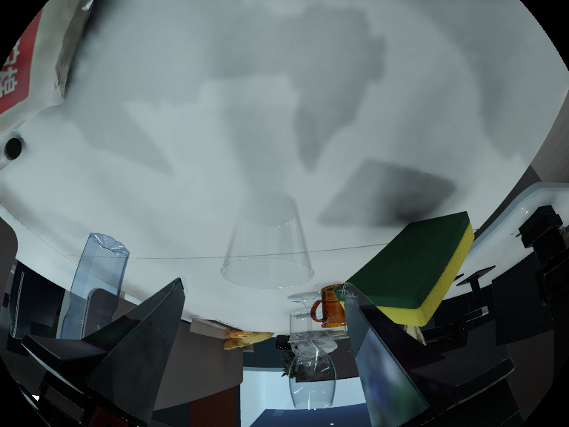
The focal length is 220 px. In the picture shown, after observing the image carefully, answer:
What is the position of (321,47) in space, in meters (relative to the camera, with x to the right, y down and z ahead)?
(0.016, -0.069, 0.072)

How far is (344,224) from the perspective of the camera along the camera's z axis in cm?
18.2

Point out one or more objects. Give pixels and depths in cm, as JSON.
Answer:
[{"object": "yellow green sponge", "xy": [411, 259], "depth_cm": 12.6}, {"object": "small clear cup", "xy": [272, 214], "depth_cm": 12.9}, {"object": "clear wine glass", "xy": [313, 384], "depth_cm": 25.7}, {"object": "blue water bottle", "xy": [102, 263], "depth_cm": 17.5}]

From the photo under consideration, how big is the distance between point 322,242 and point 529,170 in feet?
3.17

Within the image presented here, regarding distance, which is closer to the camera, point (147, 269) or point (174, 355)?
point (147, 269)

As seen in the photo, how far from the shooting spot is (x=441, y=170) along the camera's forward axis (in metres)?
0.13

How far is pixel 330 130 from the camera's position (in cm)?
10.8

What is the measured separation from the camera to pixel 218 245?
0.21m

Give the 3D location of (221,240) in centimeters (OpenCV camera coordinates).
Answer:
(-6.0, 2.6, 20.2)

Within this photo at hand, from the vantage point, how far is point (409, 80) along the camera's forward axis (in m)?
0.08

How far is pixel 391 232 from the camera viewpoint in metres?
0.20

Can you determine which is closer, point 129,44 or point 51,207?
point 129,44

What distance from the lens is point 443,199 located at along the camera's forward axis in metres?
0.15

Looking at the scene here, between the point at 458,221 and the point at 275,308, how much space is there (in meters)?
0.42

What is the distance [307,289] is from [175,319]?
0.910ft

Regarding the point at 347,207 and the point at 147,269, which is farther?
the point at 147,269

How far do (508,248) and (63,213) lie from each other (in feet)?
2.48

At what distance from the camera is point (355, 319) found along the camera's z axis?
0.09 meters
